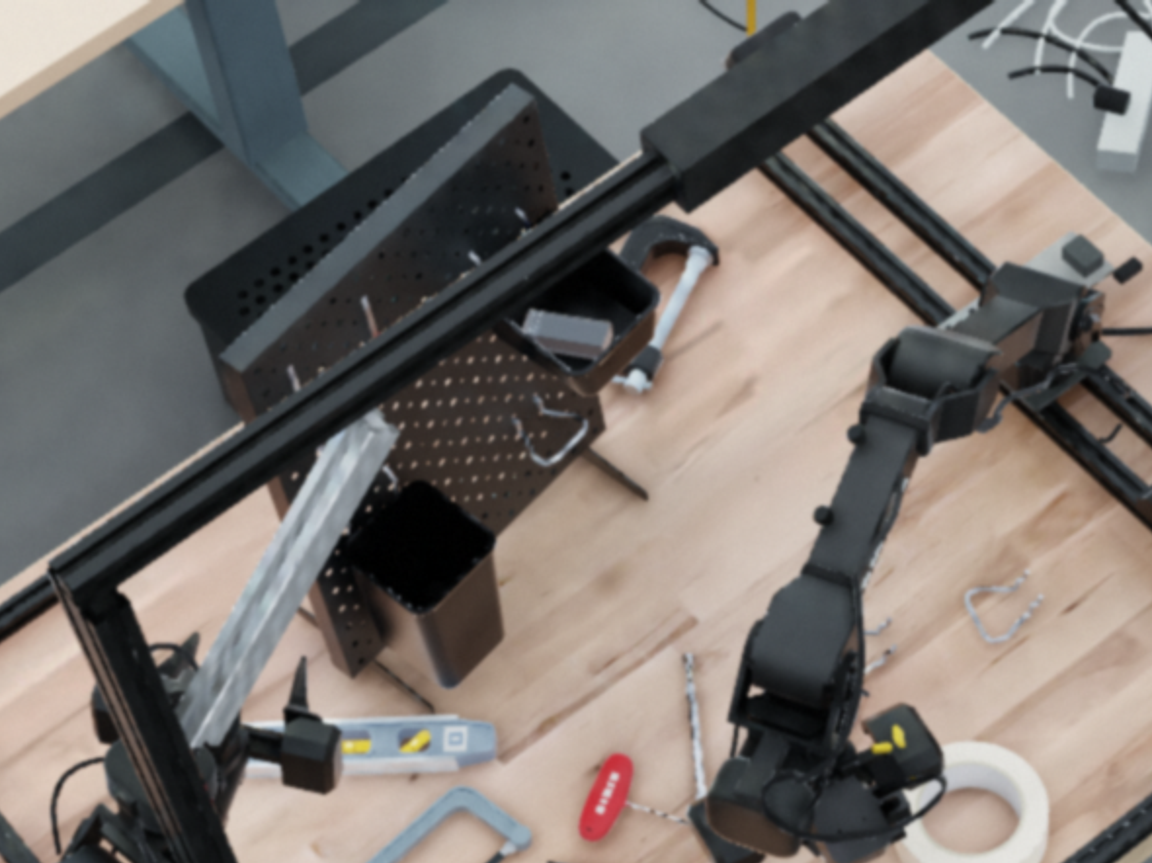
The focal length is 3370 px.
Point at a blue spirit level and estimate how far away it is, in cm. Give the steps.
Position in the image: (461, 750)
Edge pixels: (409, 716), (411, 772)
Size in pixels = √((411 - 409)² + (772 - 716)²) = 56 px
Real size ≈ 4.5 cm
Depth = focal length × real size / size in pixels = 3370 × 4.5 / 56 = 270.8 cm
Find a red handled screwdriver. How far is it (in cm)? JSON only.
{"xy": [592, 822], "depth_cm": 260.2}
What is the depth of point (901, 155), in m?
2.902
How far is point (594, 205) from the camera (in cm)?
154.3
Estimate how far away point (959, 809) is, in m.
2.591
